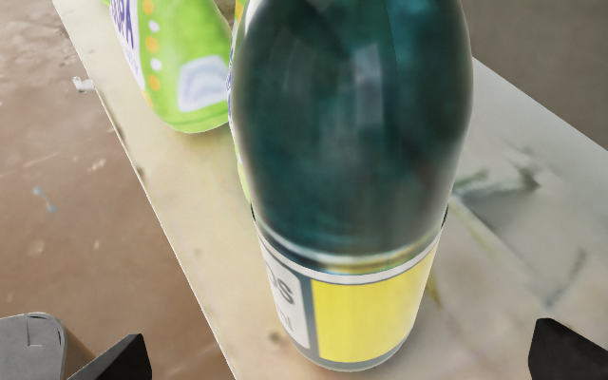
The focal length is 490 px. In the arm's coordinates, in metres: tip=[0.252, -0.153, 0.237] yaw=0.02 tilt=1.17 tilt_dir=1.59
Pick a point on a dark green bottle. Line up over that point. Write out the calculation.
Dark green bottle: at (336, 81)
Spot straight below the gripper: below the picture
Gap right in the picture ≈ 0.003 m
Gap up in the picture ≈ 0.049 m
Picture right, in the arm's axes = (cos(yaw), sin(yaw)) = (cos(0.02), sin(0.02)) = (1.000, 0.020)
Picture up, in the arm's axes = (-sin(yaw), cos(yaw)) = (-0.020, 1.000)
Move = gap right × picture right + gap up × picture up = 0.003 × (1.000, 0.020) + 0.049 × (-0.020, 1.000) = (0.002, 0.049) m
Goal = tip + move = (0.252, -0.153) + (0.002, 0.049) = (0.254, -0.104) m
Length of the move = √(0.002² + 0.049²) = 0.049 m
Lined up to begin with (within 0.02 m)? 0.049 ≥ 0.02, so no
